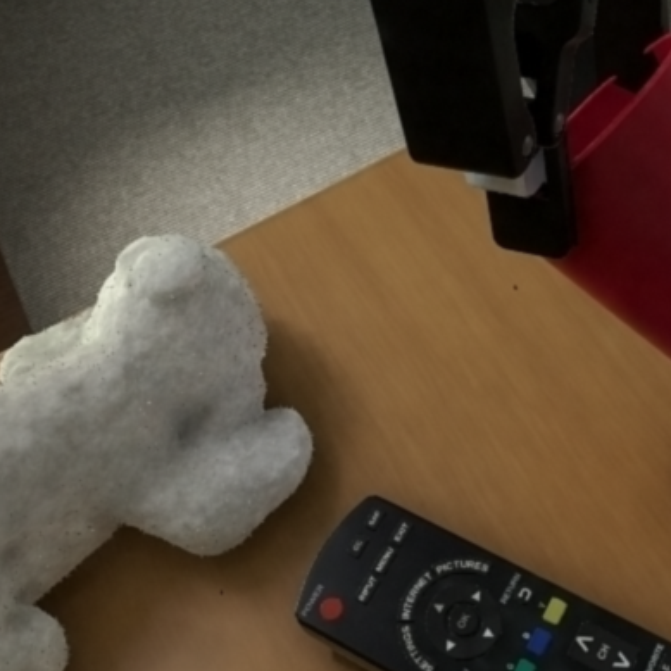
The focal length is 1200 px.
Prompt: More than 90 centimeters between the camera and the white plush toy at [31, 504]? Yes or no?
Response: No.

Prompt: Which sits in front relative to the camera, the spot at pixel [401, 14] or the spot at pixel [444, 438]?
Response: The closer one is the spot at pixel [401, 14].

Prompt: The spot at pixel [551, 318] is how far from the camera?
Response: About 45.8 centimeters from the camera.

